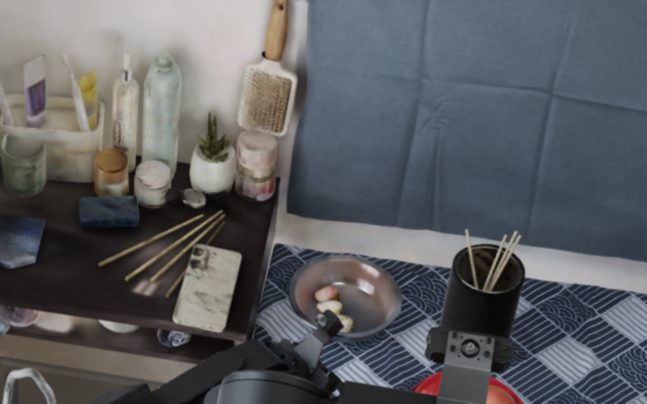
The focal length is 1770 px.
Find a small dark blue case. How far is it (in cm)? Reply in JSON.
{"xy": [89, 218], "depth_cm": 272.7}
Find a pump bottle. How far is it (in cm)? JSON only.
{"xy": [127, 135], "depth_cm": 279.0}
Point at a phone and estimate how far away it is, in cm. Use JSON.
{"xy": [198, 302], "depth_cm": 262.3}
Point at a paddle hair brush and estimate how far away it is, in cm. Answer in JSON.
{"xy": [266, 97], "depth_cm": 273.8}
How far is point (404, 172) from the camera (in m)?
2.829
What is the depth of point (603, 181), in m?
2.789
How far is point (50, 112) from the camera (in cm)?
281.1
